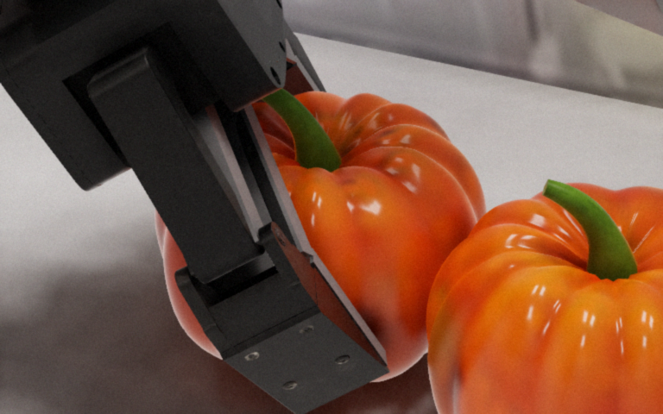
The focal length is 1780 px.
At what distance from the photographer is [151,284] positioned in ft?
1.677

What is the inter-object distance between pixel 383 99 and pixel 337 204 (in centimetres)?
5.6

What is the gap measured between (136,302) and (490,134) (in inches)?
5.45

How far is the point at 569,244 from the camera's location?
0.420 m

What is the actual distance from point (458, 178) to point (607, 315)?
0.261ft

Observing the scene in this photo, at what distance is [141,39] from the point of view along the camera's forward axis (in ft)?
1.316

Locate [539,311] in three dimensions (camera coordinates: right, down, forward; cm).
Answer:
(4.6, 2.3, 39.3)

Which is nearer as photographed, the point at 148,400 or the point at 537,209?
the point at 537,209

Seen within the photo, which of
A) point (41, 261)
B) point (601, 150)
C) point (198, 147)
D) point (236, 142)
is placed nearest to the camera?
point (198, 147)

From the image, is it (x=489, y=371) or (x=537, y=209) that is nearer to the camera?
(x=489, y=371)

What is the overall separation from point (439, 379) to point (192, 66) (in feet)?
0.306

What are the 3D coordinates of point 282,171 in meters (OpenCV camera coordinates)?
(-0.012, -0.009, 0.442)

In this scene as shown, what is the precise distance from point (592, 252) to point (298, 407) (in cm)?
8.3

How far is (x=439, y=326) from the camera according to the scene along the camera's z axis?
41.5 cm

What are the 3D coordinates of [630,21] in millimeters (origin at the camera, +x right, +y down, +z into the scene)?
(28, -17, 167)

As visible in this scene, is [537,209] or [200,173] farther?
[537,209]

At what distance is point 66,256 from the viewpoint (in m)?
0.524

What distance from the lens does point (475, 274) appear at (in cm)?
41.0

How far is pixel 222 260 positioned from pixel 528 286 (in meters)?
0.069

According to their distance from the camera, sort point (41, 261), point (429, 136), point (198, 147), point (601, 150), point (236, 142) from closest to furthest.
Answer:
point (198, 147) < point (236, 142) < point (429, 136) < point (41, 261) < point (601, 150)

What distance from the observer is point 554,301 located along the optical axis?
0.394 metres

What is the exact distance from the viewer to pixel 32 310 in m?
0.502

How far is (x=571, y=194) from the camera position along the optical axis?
1.331 feet
